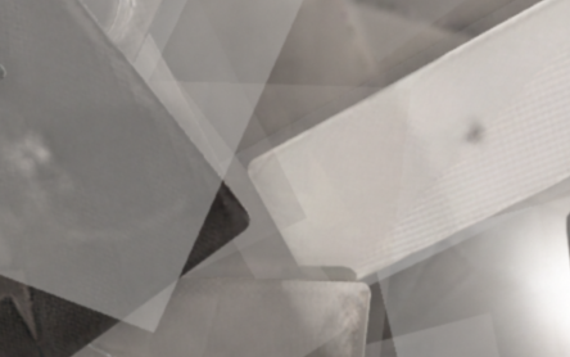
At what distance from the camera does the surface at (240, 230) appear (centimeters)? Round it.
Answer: Approximately 9cm
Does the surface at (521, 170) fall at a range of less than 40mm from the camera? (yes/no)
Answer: No
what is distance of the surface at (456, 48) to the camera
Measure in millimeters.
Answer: Approximately 92mm
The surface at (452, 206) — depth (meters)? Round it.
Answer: Approximately 0.10m
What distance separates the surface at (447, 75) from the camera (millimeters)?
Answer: Approximately 93mm
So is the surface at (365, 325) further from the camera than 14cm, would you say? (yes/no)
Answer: No
